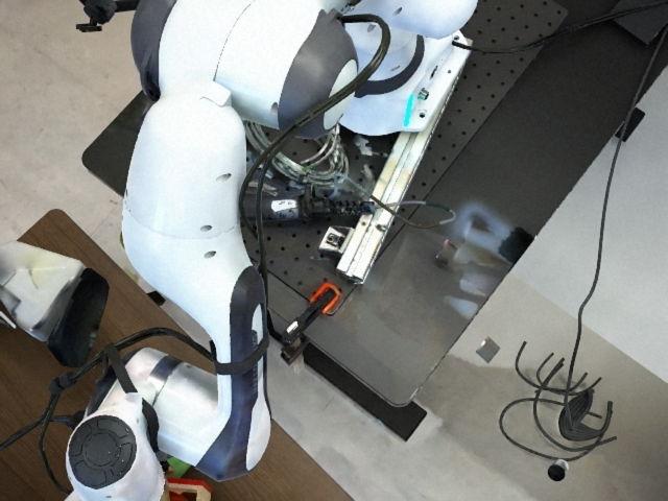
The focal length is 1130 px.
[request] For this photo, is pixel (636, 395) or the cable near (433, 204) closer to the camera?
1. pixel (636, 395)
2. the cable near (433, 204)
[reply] 2
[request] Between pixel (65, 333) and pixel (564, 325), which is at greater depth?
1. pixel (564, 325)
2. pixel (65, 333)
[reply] 1
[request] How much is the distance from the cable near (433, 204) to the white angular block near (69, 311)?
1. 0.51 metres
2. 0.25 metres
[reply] 1
